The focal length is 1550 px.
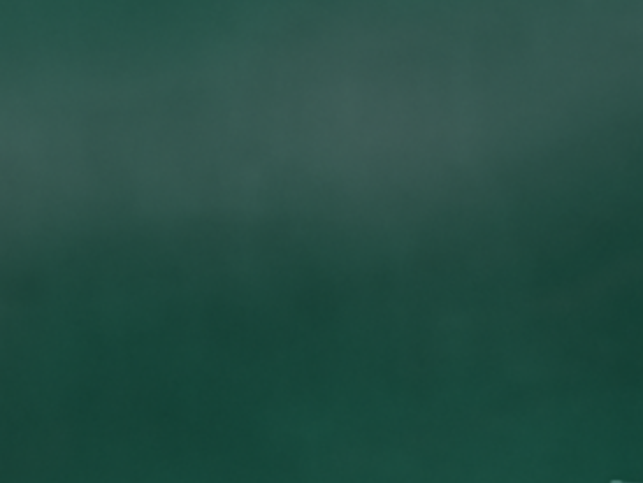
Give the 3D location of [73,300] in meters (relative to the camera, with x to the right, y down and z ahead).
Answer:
(-0.034, 0.008, 0.212)

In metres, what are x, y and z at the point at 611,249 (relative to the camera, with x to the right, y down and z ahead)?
(0.041, 0.001, 0.219)

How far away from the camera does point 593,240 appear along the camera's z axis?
8.61 inches

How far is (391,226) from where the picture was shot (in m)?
0.215

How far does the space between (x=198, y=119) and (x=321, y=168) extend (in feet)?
0.059

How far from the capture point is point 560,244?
21.8 cm

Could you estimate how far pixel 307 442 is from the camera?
22.0 cm

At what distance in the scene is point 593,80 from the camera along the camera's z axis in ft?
0.702

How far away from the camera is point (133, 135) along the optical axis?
209 mm

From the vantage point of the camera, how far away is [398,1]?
20.9 centimetres

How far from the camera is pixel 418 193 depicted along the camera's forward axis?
21.4cm

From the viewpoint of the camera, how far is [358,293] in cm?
21.6

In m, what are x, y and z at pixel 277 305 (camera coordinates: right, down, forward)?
(-0.006, 0.009, 0.216)
